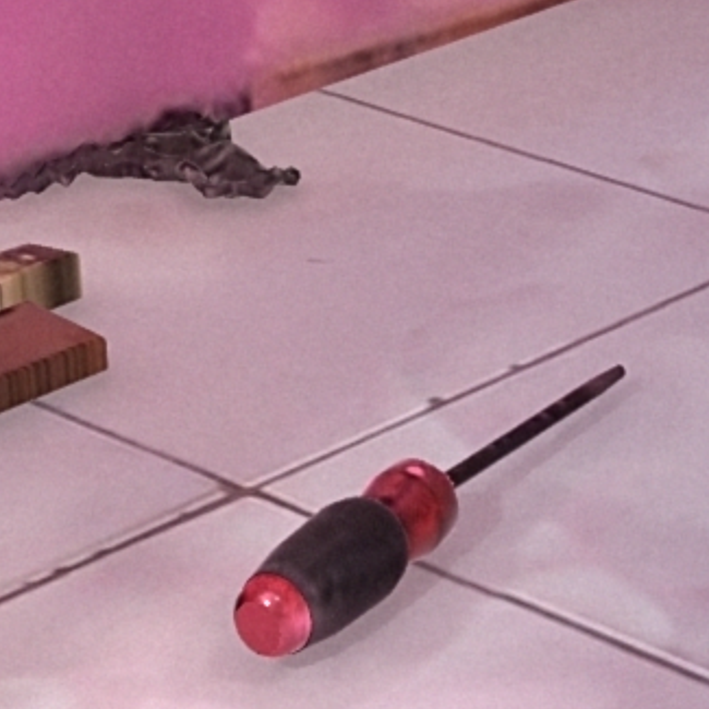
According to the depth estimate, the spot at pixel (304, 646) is 4 feet from the camera.
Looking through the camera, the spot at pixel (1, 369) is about 4 feet away.
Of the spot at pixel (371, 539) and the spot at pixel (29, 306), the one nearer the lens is the spot at pixel (371, 539).
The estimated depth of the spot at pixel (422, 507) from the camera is 4 feet.
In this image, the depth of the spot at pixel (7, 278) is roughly 5 feet.
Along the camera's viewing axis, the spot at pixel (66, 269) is 5 feet out.
